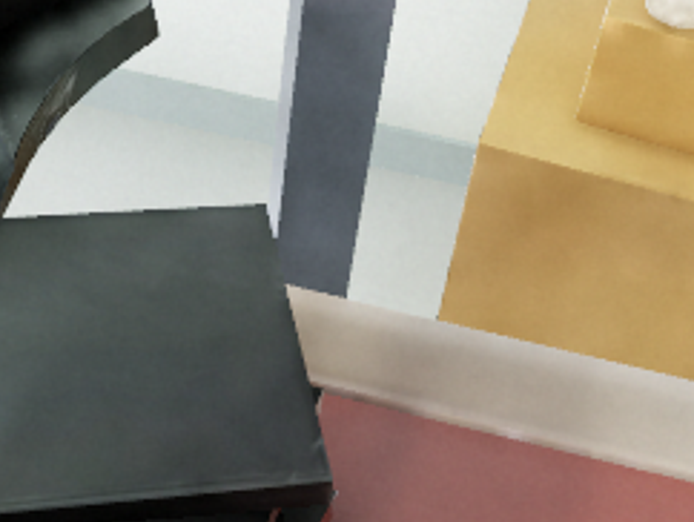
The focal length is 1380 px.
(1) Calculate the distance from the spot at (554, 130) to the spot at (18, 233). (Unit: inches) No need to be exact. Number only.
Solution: 36
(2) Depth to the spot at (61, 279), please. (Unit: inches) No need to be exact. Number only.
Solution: 12
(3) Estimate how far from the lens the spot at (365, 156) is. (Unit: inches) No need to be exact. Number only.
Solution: 27
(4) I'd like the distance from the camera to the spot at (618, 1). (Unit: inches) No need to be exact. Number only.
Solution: 45
